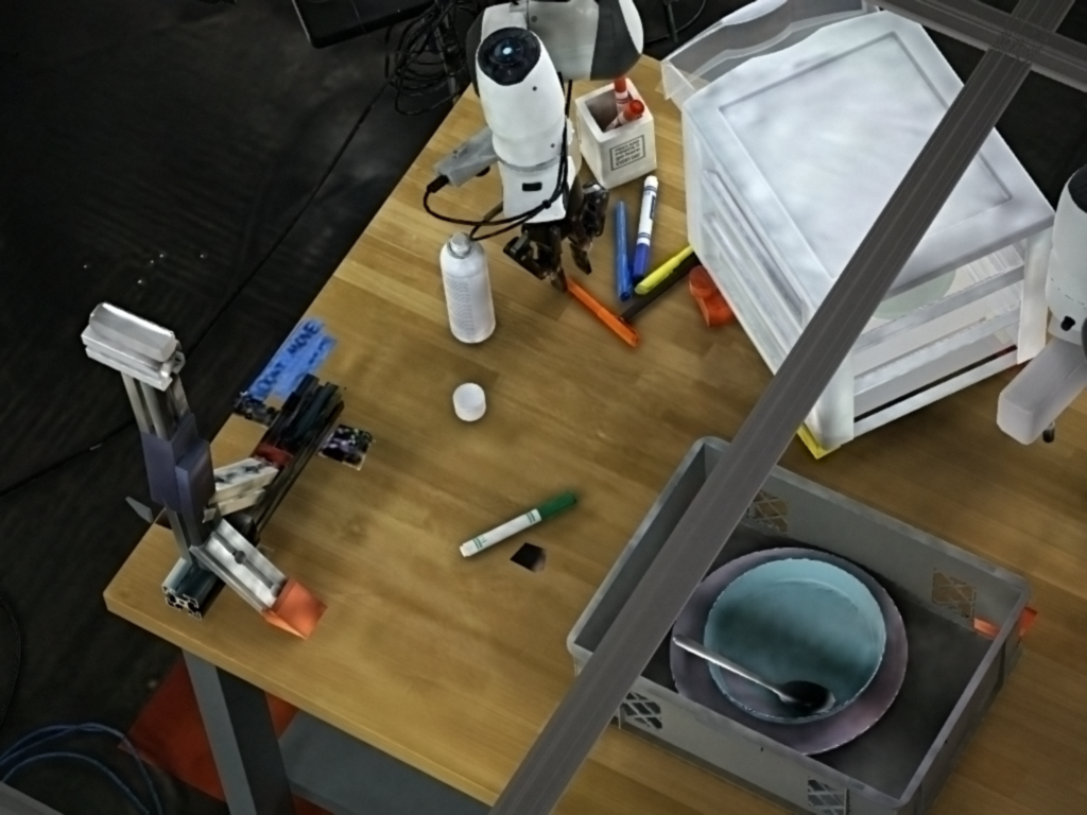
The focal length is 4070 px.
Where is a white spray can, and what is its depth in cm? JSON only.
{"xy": [480, 323], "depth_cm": 447.9}
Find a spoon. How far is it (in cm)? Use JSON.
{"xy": [789, 694], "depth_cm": 423.3}
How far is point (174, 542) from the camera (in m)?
4.399
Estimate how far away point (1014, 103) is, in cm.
557.4
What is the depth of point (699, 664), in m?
4.268
